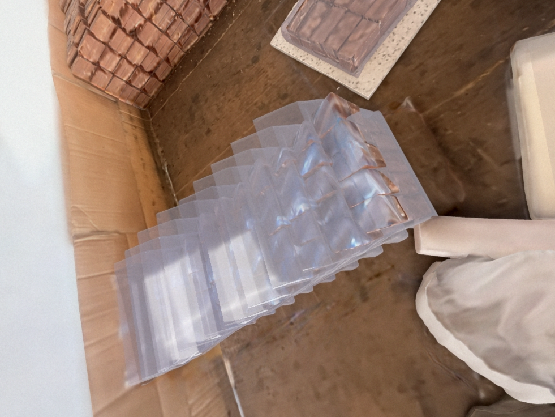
Measured in 3D, the distance from the spot at [481, 343] to the speckled board at pixel [411, 20] is 16.1 inches.
Measured in 3D, the distance from the clear plastic packaging at pixel [320, 156] to the spot at [497, 306] is 8.5 inches.
Measured in 3D, the distance from the spot at [538, 412] to the spot at [554, 242] is 6.0 inches.
Measured in 3D, the distance from the spot at [292, 56] to the spot at [367, 62] is 5.6 inches.
Relative to the camera, the speckled board at pixel [411, 20] sits at a depth of 10.8 inches.
In this image, the depth of the clear plastic packaging at pixel [320, 156] is roughly 7.5 inches.
